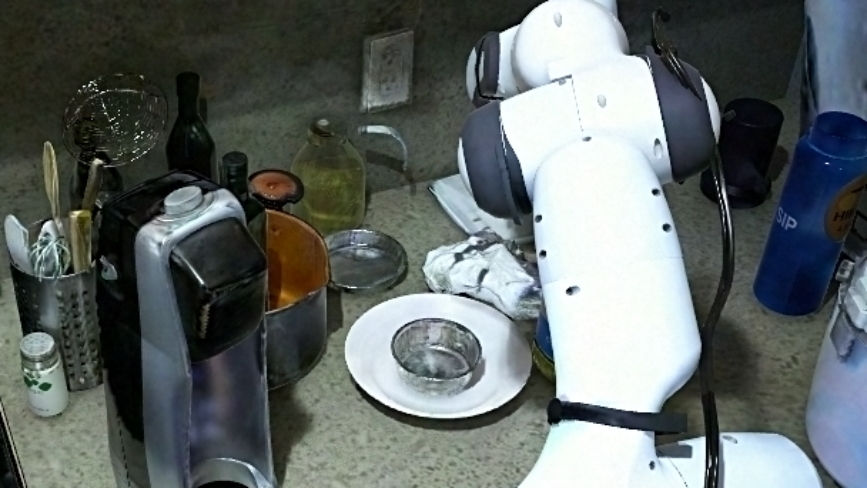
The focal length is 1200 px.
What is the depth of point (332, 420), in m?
1.45
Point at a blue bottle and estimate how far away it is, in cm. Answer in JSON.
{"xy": [837, 160], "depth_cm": 145.6}
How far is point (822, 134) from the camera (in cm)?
145.5
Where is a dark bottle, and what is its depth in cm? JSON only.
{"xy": [193, 137], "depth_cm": 156.4}
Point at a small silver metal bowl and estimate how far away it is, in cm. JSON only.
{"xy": [435, 366], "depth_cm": 151.6}
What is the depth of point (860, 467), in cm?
132.0
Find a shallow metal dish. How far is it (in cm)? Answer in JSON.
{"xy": [380, 260], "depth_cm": 169.2}
